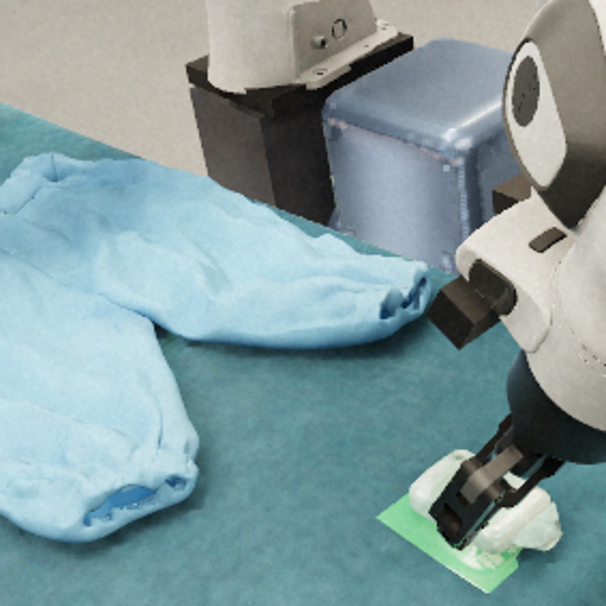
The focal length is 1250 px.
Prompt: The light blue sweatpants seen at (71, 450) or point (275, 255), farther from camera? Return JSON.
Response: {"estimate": "point (275, 255)"}

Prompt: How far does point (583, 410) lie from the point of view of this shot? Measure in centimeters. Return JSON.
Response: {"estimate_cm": 58.3}

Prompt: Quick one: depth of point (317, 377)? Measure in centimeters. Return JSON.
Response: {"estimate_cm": 93.1}

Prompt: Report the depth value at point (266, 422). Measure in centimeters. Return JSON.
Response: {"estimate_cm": 89.6}

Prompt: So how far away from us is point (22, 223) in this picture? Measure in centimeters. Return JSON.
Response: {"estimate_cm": 114.7}

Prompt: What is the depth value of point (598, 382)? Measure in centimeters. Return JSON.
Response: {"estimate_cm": 56.5}

